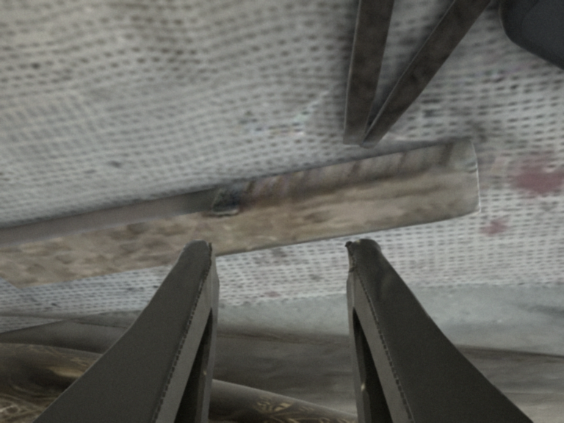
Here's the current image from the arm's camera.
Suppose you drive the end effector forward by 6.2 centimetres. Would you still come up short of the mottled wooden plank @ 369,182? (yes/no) Yes
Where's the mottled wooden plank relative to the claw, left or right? Right
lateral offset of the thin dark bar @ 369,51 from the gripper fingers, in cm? 2.5 centimetres to the right
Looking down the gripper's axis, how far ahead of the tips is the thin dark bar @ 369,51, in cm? 7.4 centimetres
